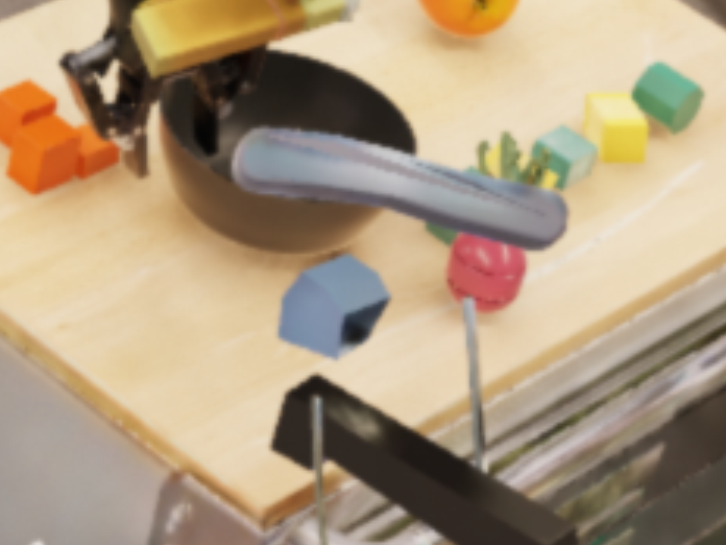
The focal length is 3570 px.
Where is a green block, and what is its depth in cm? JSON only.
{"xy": [671, 111], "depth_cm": 250.3}
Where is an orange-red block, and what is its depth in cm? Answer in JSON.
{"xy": [61, 142], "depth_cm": 227.2}
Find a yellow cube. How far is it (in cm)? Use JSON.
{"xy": [630, 142], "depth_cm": 246.7}
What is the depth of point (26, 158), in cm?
227.3
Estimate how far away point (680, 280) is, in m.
2.389
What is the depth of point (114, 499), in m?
2.170
